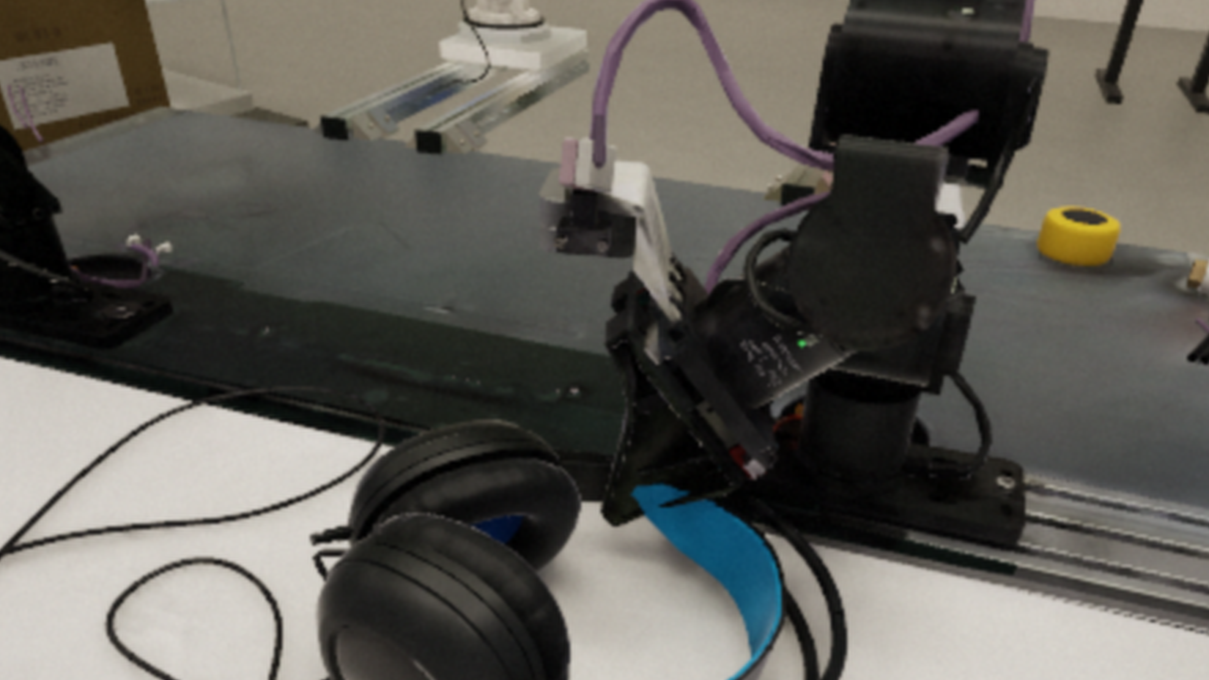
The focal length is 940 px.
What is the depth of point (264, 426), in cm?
59.2
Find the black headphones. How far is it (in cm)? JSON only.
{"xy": [467, 544], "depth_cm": 35.7}
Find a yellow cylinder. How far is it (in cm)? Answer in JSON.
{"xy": [1076, 245], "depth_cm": 83.6}
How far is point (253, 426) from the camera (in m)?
0.592
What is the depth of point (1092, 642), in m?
0.465
